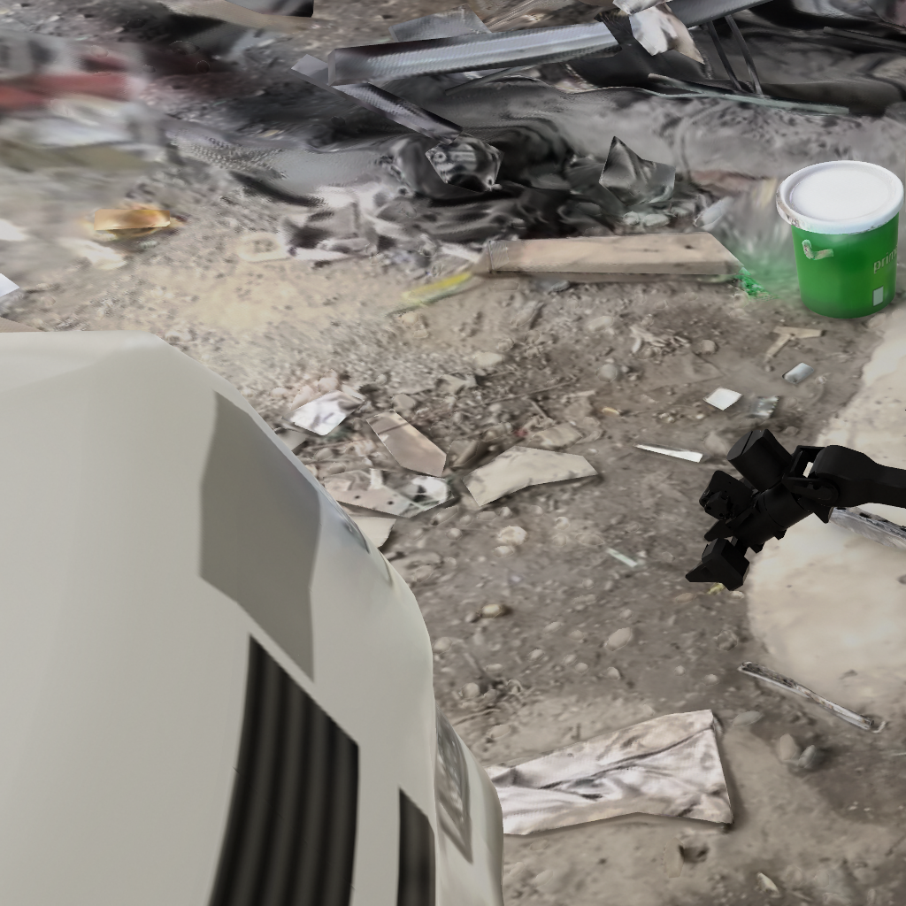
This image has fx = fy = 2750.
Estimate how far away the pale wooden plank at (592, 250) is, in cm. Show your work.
Actual span ≈ 43.8 cm
Endpoints: (489, 249), (731, 253)
Span in the image = √((731 - 489)² + (253 - 249)²) = 242 px
Depth = focal length · actual span / span in the image = 2750 · 43.8 / 242 = 497.7 cm
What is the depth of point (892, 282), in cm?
474.5
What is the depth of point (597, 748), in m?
3.89
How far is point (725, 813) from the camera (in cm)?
372.8
